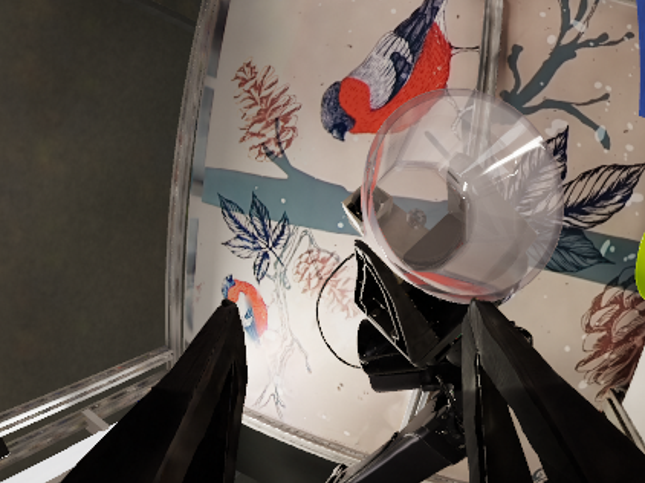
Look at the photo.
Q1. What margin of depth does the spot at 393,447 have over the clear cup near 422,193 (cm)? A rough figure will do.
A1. 13 centimetres

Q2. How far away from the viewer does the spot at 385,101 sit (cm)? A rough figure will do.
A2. 65 centimetres

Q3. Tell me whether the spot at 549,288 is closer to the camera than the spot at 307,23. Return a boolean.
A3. true

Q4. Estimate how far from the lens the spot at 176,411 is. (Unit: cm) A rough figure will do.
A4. 6 centimetres

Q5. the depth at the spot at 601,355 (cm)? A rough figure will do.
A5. 52 centimetres

